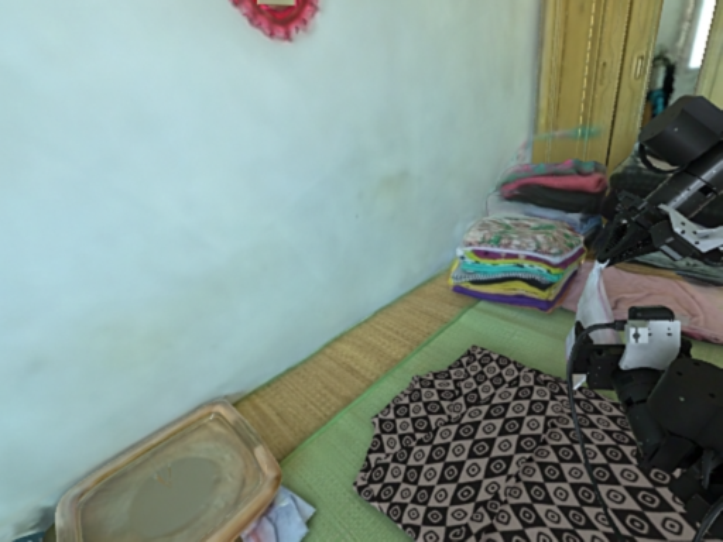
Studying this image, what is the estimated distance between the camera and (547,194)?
1.29m

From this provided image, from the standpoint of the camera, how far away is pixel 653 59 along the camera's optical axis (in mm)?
1186

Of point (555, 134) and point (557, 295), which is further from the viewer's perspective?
point (555, 134)

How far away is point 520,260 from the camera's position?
1013 mm

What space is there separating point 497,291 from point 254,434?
0.80 meters

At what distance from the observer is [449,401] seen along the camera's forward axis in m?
0.78

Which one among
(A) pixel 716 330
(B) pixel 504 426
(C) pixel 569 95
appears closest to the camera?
(B) pixel 504 426

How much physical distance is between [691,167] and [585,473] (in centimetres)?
50.8

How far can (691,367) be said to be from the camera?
0.35 meters

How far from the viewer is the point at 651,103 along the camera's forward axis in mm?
1234

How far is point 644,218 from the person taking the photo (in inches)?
18.88

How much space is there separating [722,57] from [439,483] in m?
1.51

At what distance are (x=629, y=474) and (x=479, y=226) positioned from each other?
74.3cm

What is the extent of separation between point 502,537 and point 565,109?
5.058 ft

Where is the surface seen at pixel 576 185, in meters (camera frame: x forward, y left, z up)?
(1.271, -0.791, 0.314)

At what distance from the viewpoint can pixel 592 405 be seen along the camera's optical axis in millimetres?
710

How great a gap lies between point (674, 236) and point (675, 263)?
0.89 metres

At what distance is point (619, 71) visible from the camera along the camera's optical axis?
1.27 meters

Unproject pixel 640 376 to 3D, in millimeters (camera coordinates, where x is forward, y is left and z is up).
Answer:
(429, -346, -130)

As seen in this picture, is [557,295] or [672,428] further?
[557,295]

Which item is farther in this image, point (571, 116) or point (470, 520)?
point (571, 116)

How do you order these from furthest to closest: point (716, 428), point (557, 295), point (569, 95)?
point (569, 95) > point (557, 295) > point (716, 428)

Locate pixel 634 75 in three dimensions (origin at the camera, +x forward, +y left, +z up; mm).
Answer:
(1240, -979, 701)
